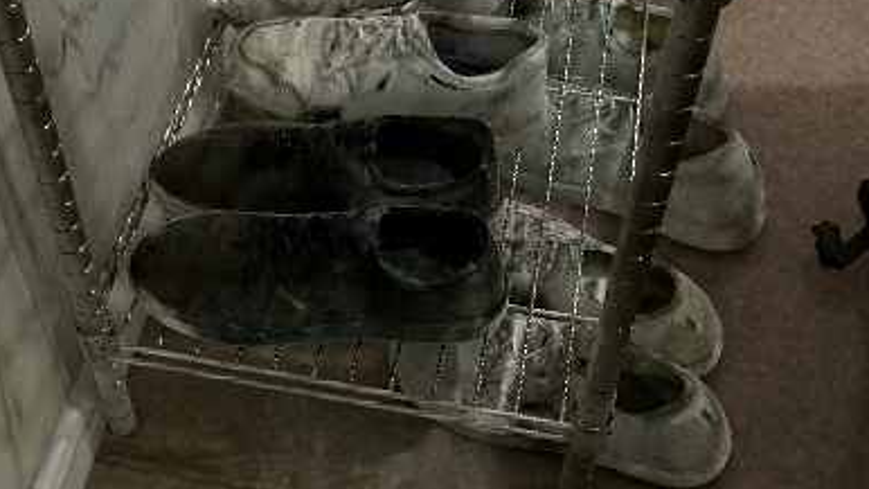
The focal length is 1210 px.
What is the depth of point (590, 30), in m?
1.233
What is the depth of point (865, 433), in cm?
100.7
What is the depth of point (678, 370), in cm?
96.8
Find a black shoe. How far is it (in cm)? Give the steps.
Pixel: (408, 296)
Edge pixels: (128, 278), (508, 273)
Span in the image = √((508 - 128)² + (278 - 273)²) = 380 px
Actual span ≈ 28.3 cm
Depth = focal length × actual span / span in the image = 1210 × 28.3 / 380 = 90.1 cm
